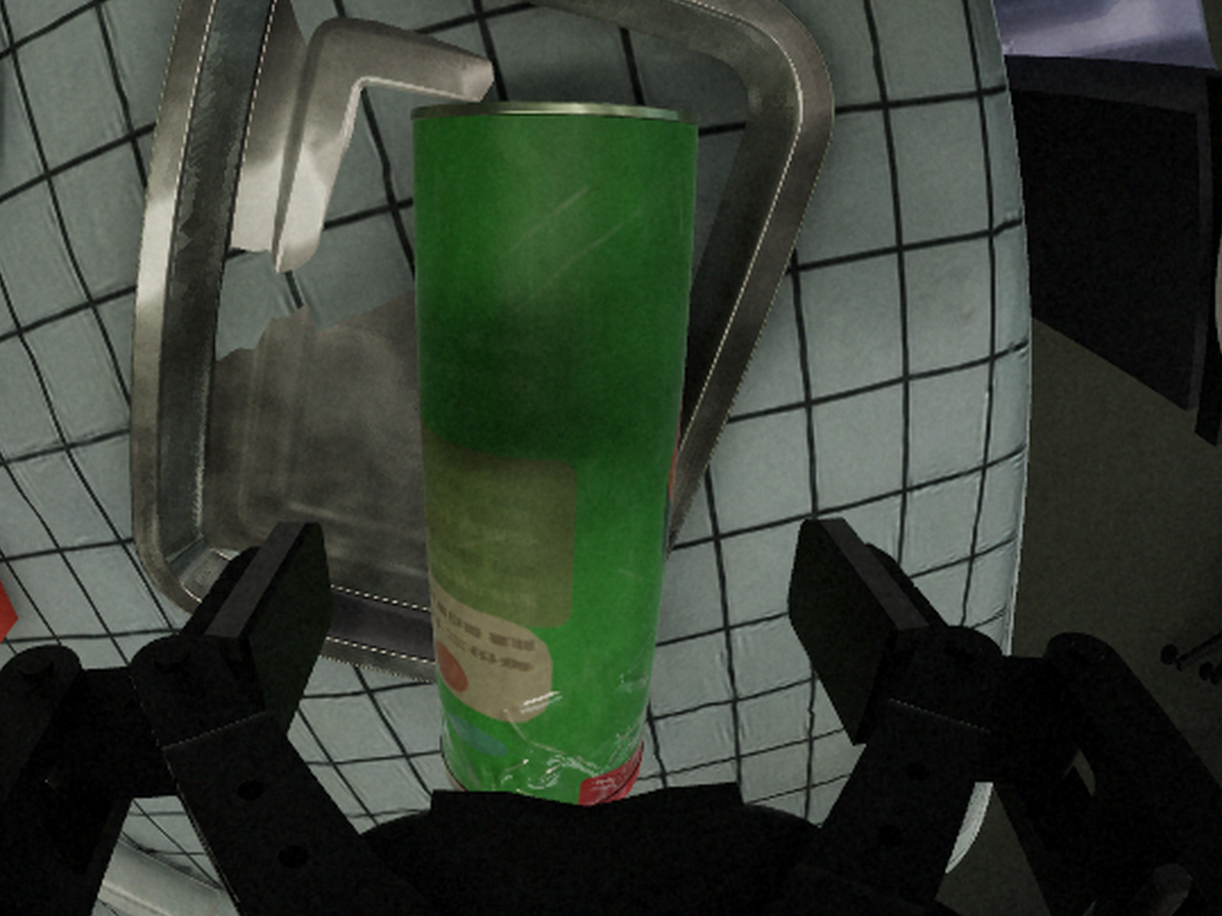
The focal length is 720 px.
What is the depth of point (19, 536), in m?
0.253
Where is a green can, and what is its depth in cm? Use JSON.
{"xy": [529, 329], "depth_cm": 14.5}
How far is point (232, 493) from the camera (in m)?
0.241
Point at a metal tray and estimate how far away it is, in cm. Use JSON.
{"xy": [218, 456], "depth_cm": 23.5}
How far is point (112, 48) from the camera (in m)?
0.182
